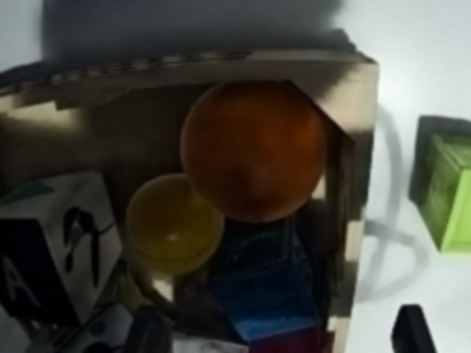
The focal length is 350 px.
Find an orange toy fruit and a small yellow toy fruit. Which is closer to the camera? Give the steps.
Orange toy fruit: at (232, 126), depth ≈ 13.7 cm
Small yellow toy fruit: at (171, 213), depth ≈ 17.4 cm
Comparison: 13.7 < 17.4
Closer to the camera: orange toy fruit
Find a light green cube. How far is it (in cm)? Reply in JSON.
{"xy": [466, 213], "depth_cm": 17.6}
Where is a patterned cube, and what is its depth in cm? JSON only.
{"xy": [30, 251], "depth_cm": 15.8}
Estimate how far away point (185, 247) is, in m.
0.182
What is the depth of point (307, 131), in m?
0.146
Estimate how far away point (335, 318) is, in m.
0.216
